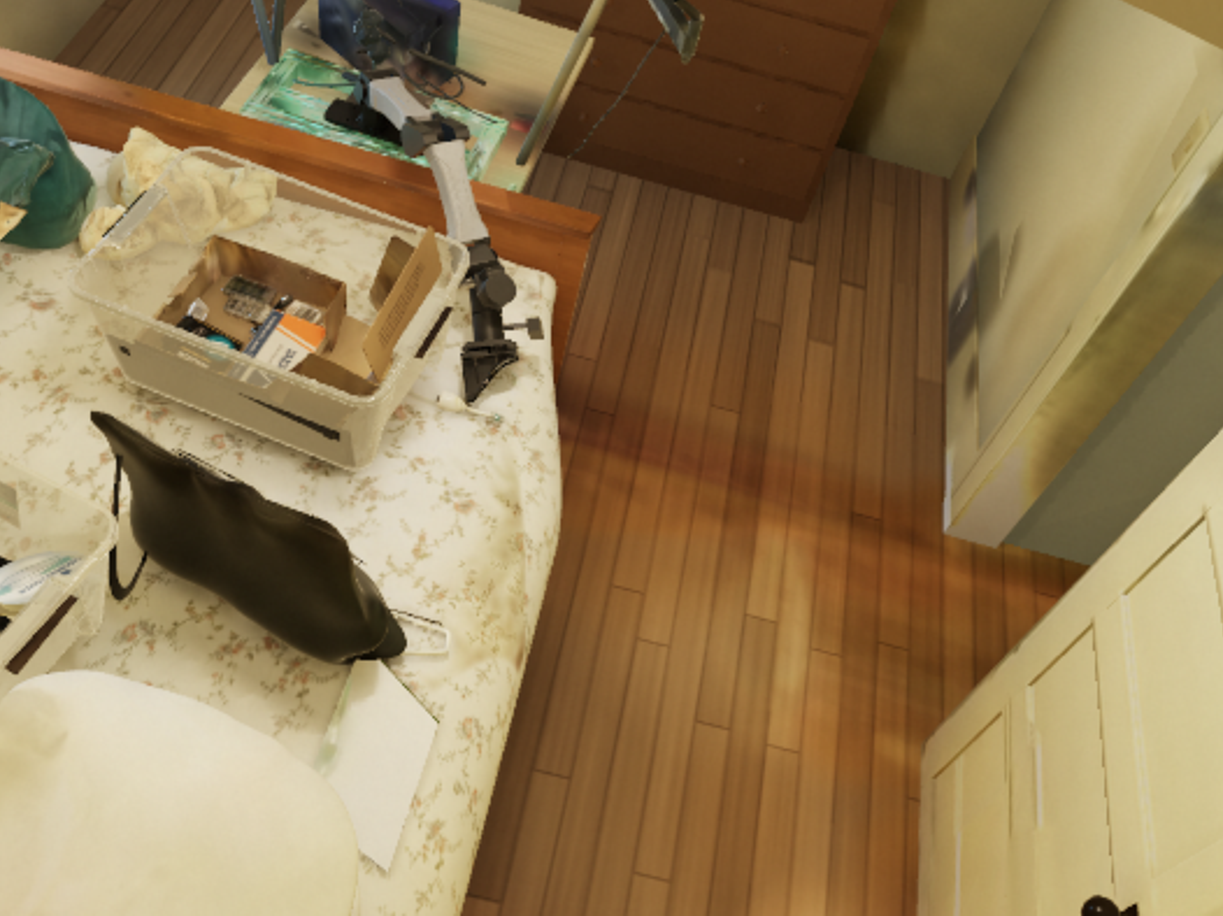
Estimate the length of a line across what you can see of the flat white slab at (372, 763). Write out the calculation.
Physical size ≈ 15.0 cm
Endpoints: (321, 745), (418, 779)
Apparent size = sqrt((418 - 321)^2 + (779 - 745)^2) = 103 px
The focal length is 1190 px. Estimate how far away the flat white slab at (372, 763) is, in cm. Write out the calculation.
Depth = focal length * physical size / apparent size = 1190 * 15.0 / 103 = 173.3 cm
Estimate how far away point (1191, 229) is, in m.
2.285
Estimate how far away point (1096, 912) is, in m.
1.699
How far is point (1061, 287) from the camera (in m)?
2.835
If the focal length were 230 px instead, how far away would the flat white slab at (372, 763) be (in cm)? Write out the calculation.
Depth = focal length * physical size / apparent size = 230 * 15.0 / 103 = 33.5 cm
